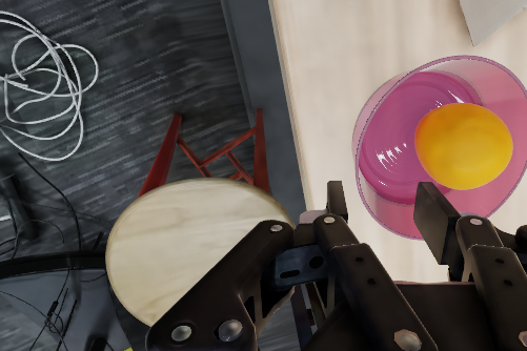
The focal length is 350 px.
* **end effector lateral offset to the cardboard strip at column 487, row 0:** Right: 7.9 cm.
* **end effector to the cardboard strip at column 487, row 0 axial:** 9.2 cm.
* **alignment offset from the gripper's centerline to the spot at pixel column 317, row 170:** Left: 2.9 cm and down: 1.7 cm.
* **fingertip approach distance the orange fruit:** 4.8 cm.
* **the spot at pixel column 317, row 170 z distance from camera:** 25.2 cm.
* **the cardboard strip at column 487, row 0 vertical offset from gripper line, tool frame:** Up: 9.5 cm.
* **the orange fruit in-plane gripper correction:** Right: 5.1 cm and up: 0.7 cm.
